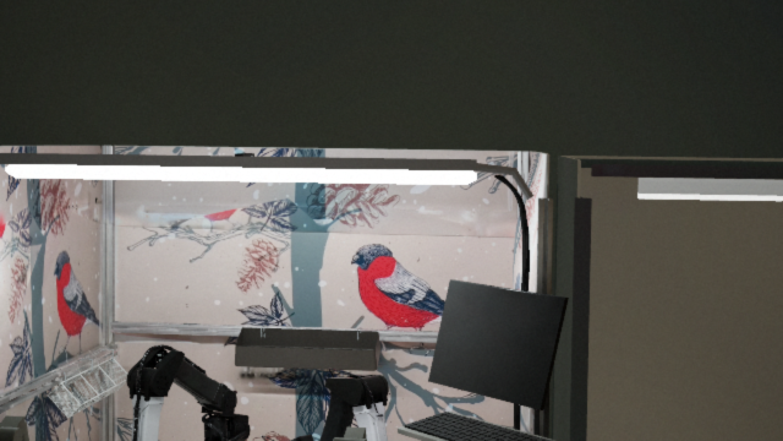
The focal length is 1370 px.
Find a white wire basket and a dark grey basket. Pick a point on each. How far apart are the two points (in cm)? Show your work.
White wire basket: pixel (85, 374), depth ~ 373.8 cm
Dark grey basket: pixel (277, 346), depth ~ 396.3 cm
Difference in the image plane ~ 50.8 cm
Depth difference = 396.3 - 373.8 = 22.5 cm
Total distance = sqrt(difference in the image plane**2 + depth difference**2) = sqrt(50.8**2 + 22.5**2) = 55.6 cm
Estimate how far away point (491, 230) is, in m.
3.933
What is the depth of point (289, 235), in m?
3.995
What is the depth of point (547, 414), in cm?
285.7
